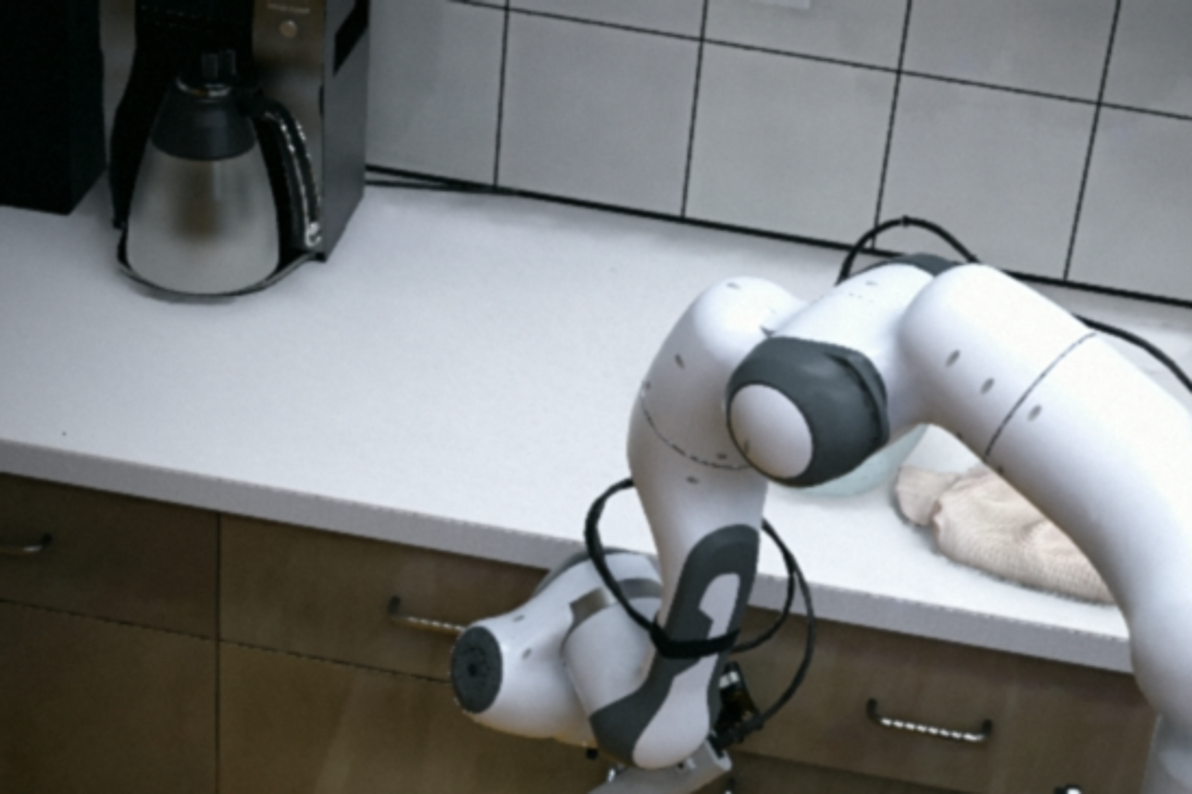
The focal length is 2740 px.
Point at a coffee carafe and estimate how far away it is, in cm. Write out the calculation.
Position in the image: (216, 216)
Endpoints: (224, 46), (224, 293)
Span in pixels = 293 − 46 = 247 px
Actual span ≈ 23.1 cm
Depth = focal length × actual span ÷ span in pixels = 2740 × 23.1 ÷ 247 = 256.3 cm
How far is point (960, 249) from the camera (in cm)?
185.9
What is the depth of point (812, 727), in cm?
241.3
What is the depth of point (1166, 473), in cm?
169.1
